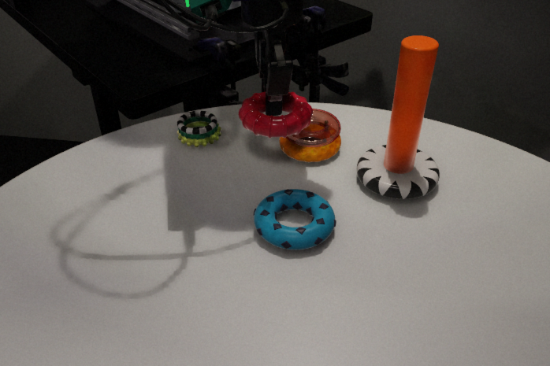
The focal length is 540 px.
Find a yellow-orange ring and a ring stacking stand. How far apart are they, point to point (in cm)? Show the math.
Yellow-orange ring: pixel (300, 153), depth: about 75.0 cm
Ring stacking stand: pixel (378, 166), depth: about 70.8 cm
Difference in the image plane: about 9.9 cm
Depth difference = 75.0 - 70.8 = 4.2 cm
Distance = sqrt(difference in the image plane^2 + depth difference^2) = sqrt(9.9^2 + 4.2^2) = 10.8 cm
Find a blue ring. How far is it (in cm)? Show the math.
Location: (284, 201)
Edges: (253, 219), (334, 219)
Size in pixels = 334 - 253 = 81 px
Physical size: about 9.4 cm
Depth = focal length * physical size / size in pixels = 540 * 9.4 / 81 = 62.7 cm
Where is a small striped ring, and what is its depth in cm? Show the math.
Location: (195, 131)
Edges: (177, 122), (217, 122)
Size in pixels = 217 - 177 = 40 px
Physical size: about 6.0 cm
Depth = focal length * physical size / size in pixels = 540 * 6.0 / 40 = 81.0 cm
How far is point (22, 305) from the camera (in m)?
0.58
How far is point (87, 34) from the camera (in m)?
1.16
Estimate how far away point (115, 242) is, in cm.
65.0
